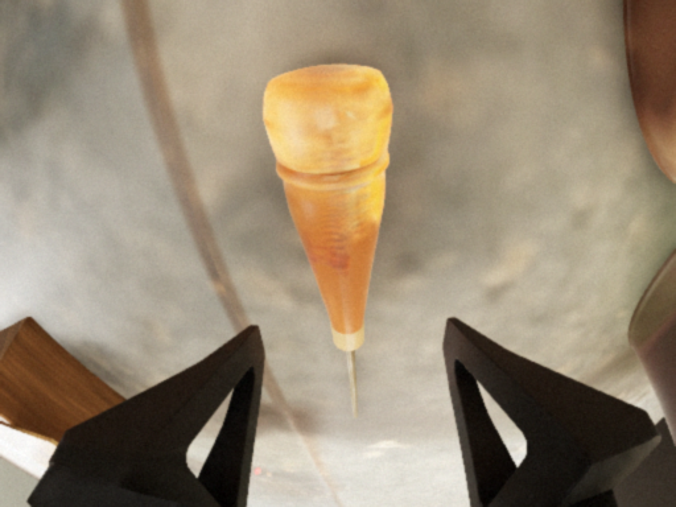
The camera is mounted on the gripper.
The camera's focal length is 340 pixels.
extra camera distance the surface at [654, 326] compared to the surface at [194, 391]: 92 millimeters
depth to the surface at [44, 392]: 183 millimeters
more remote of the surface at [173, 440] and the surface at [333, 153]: the surface at [333, 153]
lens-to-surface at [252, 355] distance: 104 millimeters
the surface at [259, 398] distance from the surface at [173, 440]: 55 millimeters
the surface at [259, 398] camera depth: 107 millimeters
